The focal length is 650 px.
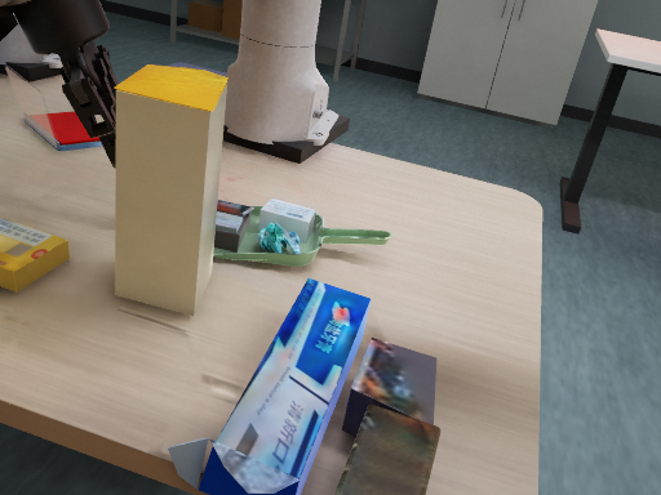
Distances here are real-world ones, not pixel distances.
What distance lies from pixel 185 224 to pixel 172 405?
15.1cm

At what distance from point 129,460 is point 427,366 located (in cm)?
23.4

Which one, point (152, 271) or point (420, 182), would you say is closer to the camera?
point (152, 271)

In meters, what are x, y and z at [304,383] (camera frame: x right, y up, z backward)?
(-0.019, -0.100, -0.480)

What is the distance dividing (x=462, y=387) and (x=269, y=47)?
0.565 m

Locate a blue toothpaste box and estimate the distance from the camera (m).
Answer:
(240, 462), 0.404 m

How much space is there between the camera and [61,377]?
508 millimetres

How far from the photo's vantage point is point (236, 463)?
402 millimetres

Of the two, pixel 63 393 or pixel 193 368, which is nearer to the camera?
pixel 63 393

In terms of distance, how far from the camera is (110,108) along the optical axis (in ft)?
2.077

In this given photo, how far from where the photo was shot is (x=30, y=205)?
2.411ft

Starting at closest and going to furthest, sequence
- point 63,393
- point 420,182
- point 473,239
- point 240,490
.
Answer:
point 240,490 → point 63,393 → point 473,239 → point 420,182

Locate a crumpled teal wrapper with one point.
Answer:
[270, 242]

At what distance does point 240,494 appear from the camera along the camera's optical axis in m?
0.424

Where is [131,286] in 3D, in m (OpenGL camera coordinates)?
(-0.183, -0.036, -0.601)

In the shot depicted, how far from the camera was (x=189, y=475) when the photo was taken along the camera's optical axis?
42.7 centimetres

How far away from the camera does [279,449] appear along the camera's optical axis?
0.421 m

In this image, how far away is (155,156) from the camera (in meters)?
0.531

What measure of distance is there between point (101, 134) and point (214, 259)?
0.170 metres
